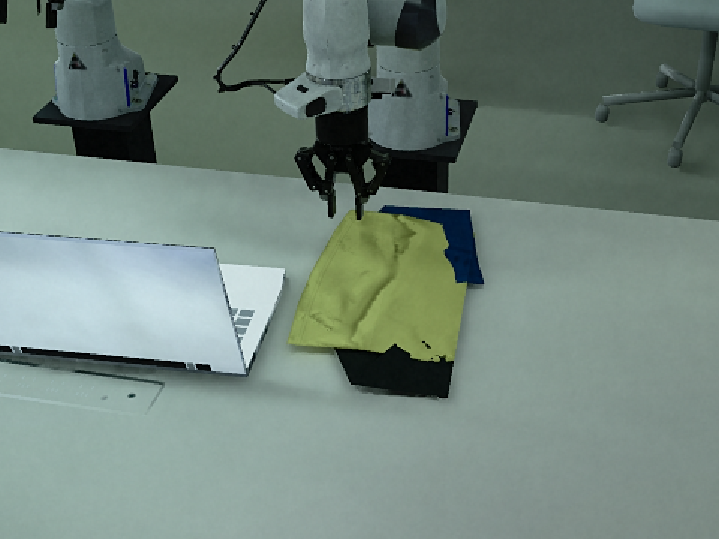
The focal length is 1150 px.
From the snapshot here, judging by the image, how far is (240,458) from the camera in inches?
54.80

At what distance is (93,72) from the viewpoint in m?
2.127

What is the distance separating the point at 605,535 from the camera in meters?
1.270

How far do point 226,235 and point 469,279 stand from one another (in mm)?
403

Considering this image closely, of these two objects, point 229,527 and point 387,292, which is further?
point 387,292

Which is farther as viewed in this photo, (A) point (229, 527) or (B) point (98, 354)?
(B) point (98, 354)

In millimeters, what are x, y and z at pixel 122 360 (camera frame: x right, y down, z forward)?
(-315, 120, 1531)

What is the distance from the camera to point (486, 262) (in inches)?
68.46

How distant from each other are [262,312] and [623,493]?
56.8cm

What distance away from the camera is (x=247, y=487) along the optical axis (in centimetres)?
135.1

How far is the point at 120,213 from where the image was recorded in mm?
1893

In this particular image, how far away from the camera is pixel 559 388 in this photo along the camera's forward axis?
1.485 m

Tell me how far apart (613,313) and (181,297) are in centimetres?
61.6

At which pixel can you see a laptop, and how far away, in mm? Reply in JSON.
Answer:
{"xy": [199, 333], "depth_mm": 1453}

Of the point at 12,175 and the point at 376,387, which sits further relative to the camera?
the point at 12,175

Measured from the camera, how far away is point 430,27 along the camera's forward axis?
1.534m

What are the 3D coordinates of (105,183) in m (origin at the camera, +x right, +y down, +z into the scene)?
(-0.436, -0.148, 1.980)

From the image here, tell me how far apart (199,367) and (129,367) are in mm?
105

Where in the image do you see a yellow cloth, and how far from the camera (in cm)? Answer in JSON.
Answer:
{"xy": [387, 270], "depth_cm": 169.4}
